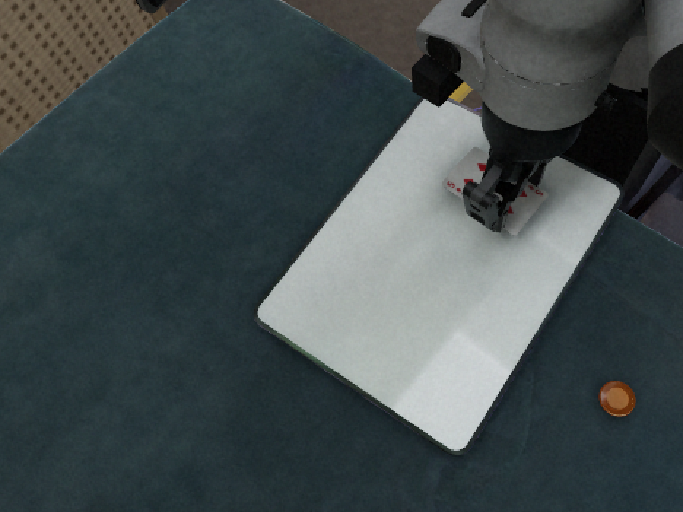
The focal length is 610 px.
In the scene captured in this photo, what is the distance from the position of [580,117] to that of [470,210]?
13.4cm

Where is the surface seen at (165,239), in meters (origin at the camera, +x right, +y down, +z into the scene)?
(-0.172, -0.015, 0.617)

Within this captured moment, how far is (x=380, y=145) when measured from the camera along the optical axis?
630mm

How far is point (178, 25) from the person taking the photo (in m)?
0.735

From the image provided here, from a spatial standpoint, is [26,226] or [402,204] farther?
[26,226]

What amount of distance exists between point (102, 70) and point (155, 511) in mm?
483

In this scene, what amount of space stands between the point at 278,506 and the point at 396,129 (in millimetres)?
377

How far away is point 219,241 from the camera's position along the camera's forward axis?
0.608 m

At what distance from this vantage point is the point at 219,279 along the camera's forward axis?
591mm

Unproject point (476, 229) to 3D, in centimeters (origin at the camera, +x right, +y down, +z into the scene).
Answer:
(12.9, -2.5, 57.0)

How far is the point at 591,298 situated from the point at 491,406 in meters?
0.138

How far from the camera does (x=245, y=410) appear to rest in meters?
0.535

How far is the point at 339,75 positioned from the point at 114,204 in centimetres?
27.2

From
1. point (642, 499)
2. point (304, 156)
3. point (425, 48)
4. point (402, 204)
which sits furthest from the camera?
point (304, 156)

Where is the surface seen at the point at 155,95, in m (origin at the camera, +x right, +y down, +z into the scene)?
(-0.202, -0.176, 0.695)

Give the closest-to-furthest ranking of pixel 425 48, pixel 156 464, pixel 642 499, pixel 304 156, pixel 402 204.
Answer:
pixel 425 48
pixel 642 499
pixel 156 464
pixel 402 204
pixel 304 156

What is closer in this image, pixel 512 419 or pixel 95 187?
pixel 512 419

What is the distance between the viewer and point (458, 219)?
22.70 inches

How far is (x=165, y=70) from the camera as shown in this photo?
0.708 m

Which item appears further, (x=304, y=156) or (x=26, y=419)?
(x=304, y=156)

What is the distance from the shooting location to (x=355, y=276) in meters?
0.567

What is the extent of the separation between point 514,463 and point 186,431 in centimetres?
28.1

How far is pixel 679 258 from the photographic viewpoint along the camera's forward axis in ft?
1.753
